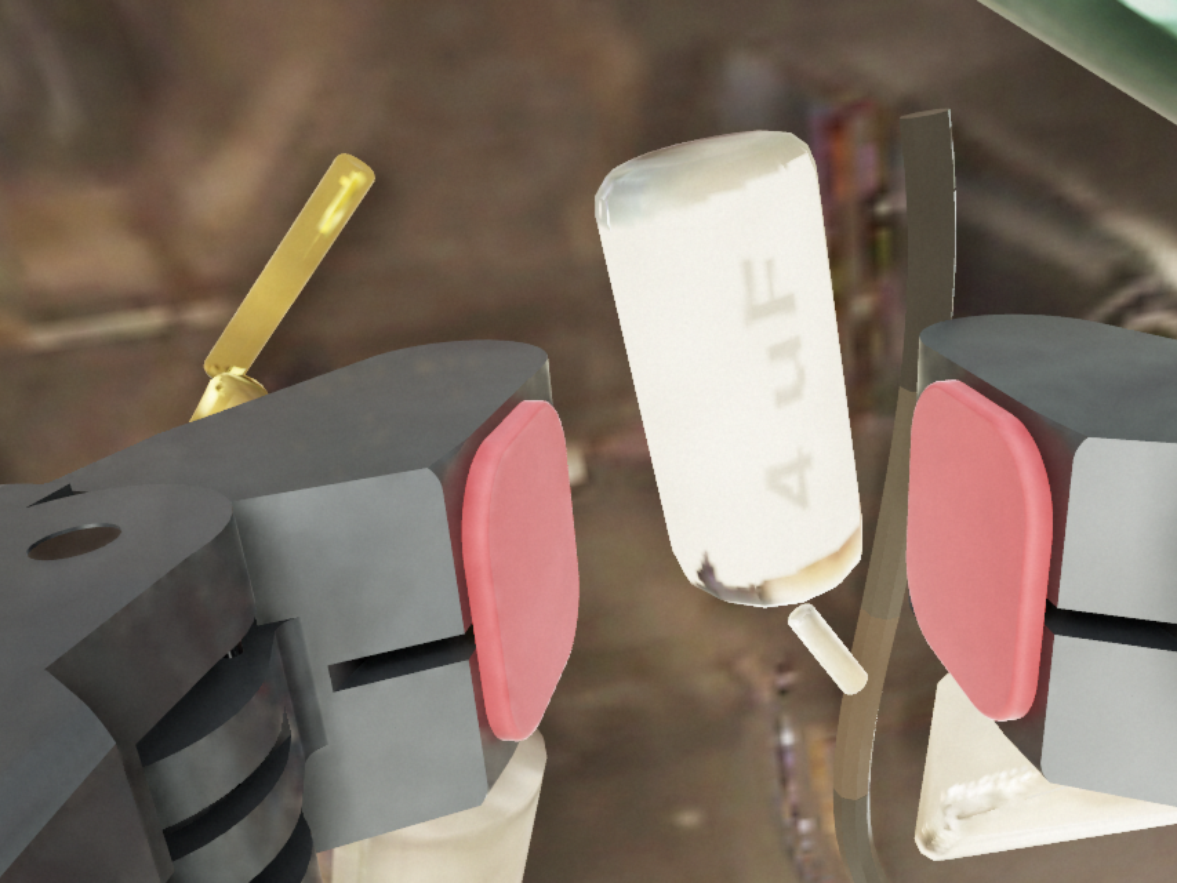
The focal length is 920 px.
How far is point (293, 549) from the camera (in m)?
0.08
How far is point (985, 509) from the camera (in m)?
0.10
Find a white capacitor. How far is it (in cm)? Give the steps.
Position in the image: (744, 476)
Opposite edges: (698, 139), (761, 606)
Size in the image = sqrt((761 - 698)**2 + (606 - 139)**2) = 471 px
Physical size ~ 6.1 cm
Depth = focal length * physical size / size in the image = 920 * 6.1 / 471 = 11.9 cm
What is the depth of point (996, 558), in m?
0.09
